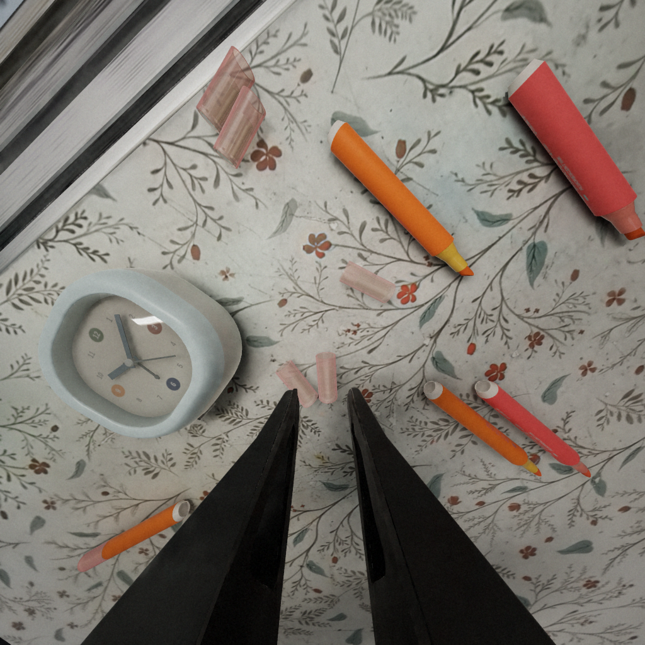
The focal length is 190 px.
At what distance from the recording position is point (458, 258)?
12.0 centimetres

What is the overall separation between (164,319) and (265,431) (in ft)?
0.271

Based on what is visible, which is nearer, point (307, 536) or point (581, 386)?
point (581, 386)

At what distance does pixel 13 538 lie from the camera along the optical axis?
0.198 metres

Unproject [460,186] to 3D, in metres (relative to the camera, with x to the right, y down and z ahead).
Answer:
(0.090, -0.089, 0.123)

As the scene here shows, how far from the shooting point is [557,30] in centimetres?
10.6

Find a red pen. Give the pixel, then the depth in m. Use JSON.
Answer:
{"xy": [567, 121], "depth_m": 0.102}

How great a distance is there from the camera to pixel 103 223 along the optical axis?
13.3 centimetres

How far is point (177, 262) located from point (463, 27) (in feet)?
0.741

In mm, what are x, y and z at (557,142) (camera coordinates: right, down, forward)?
(135, -103, 108)

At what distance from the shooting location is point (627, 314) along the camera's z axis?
0.136 metres

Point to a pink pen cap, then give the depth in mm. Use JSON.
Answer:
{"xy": [325, 383], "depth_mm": 136}

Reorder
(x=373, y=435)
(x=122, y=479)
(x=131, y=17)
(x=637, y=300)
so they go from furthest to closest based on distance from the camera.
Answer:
(x=122, y=479) > (x=637, y=300) > (x=131, y=17) > (x=373, y=435)

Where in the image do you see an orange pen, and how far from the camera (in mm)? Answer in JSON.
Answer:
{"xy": [402, 203], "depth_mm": 112}

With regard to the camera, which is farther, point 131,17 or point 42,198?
point 42,198

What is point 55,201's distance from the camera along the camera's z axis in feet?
0.431

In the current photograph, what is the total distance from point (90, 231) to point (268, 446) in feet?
0.641

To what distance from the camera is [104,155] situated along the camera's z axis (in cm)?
12.5

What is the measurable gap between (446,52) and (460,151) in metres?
0.052

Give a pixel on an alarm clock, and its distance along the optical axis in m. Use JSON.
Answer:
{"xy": [120, 326], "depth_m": 0.100}

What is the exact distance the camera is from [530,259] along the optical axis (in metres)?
0.131
